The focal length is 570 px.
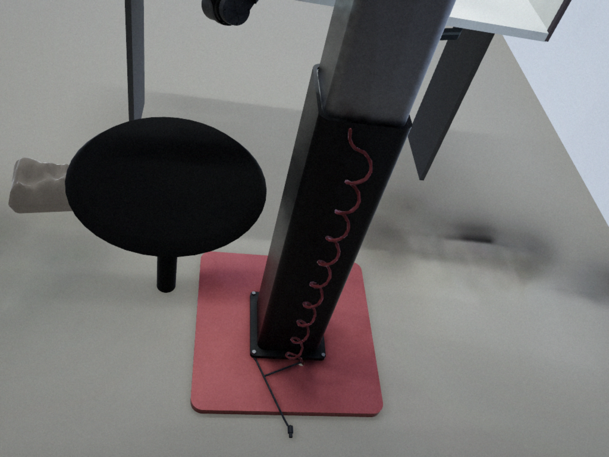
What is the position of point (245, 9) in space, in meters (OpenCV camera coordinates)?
(-0.112, -0.420, 1.097)

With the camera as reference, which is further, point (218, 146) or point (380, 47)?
point (218, 146)

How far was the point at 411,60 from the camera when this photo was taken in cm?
84.4

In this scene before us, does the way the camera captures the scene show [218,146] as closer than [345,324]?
Yes

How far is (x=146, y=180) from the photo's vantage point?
1.21m

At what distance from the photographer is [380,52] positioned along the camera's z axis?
83.0 cm

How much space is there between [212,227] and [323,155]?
1.054 ft

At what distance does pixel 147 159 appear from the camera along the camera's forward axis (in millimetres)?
1248

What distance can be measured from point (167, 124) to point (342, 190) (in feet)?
1.74

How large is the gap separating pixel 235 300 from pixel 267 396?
0.28 metres

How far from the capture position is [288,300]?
127.8cm

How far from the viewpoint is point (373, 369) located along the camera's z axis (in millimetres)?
1476

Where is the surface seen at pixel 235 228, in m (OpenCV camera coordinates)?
(-0.144, 0.001, 1.187)

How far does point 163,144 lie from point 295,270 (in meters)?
0.42

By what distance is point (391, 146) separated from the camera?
95.6 cm

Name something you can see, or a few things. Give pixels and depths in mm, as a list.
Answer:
- black round disc (162,199): 1180 mm

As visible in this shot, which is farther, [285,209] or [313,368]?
[313,368]

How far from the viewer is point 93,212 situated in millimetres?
1130
